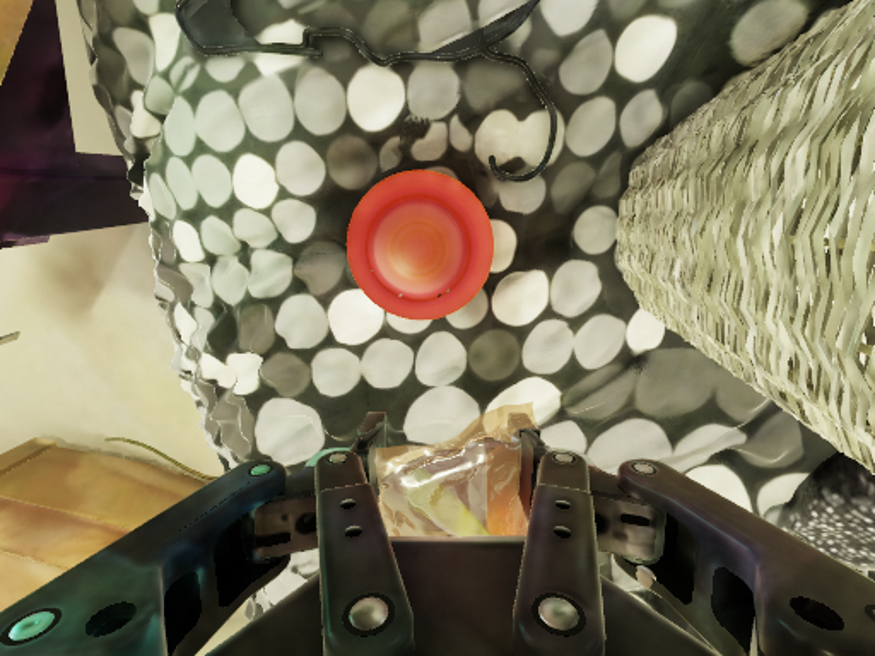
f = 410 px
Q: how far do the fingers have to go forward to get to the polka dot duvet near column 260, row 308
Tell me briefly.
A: 254 mm forward.
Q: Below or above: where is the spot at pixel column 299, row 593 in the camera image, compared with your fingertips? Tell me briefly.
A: The spot at pixel column 299, row 593 appears below the fingertips in the camera image.
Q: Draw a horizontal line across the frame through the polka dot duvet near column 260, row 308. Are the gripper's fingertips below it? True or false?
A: True.
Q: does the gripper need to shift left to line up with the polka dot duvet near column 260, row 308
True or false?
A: True.
